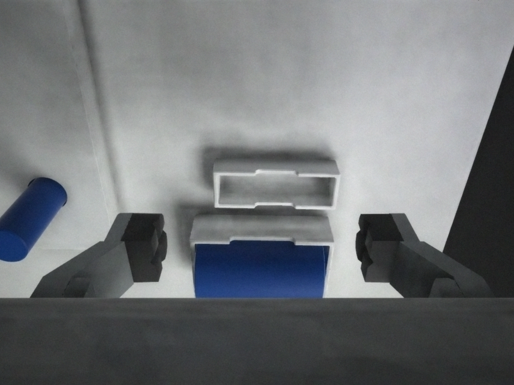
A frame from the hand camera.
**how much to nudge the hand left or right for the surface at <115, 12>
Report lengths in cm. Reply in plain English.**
Measured sideways from the fingers, the position of the surface at <115, 12> is 5.4 cm left.

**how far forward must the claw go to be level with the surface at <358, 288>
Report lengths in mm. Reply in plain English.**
In the gripper's forward direction, the gap from the tips to the surface at <358, 288> measures 47 mm.

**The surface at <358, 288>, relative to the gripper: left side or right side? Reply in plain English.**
Relative to the gripper, the surface at <358, 288> is on the right.

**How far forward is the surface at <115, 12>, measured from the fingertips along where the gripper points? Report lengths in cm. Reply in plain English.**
The axial distance from the jaws to the surface at <115, 12> is 4.8 cm.

